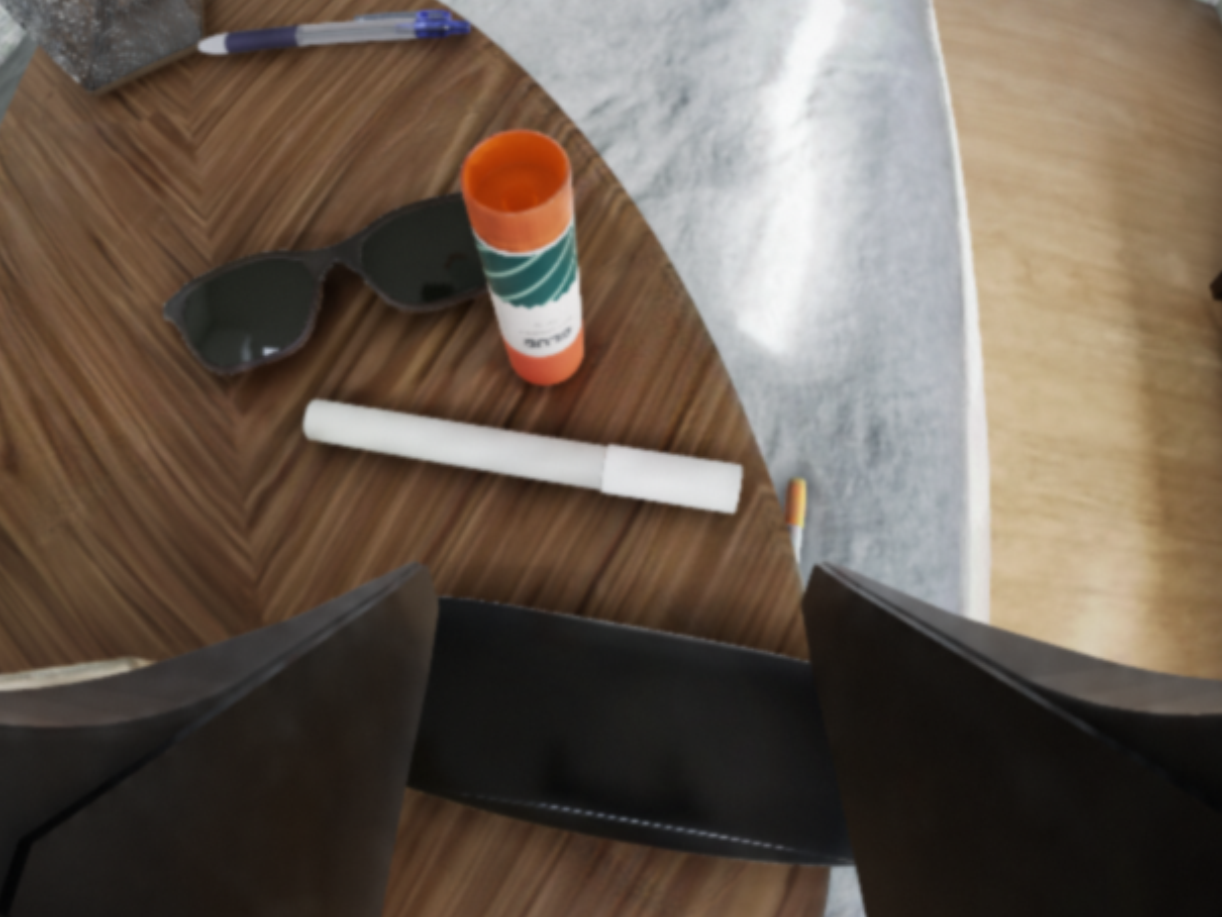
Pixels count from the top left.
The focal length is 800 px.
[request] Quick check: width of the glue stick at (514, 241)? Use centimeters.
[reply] It measures about 2.5 centimeters.
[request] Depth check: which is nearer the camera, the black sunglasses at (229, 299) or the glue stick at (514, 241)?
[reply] The glue stick sits closer.
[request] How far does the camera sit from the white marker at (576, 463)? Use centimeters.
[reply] Approximately 25.0 centimeters.
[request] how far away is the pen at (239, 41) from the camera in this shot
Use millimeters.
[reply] Depth: 324 millimeters.
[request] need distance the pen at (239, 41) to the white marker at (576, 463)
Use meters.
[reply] It comes to 0.270 meters.
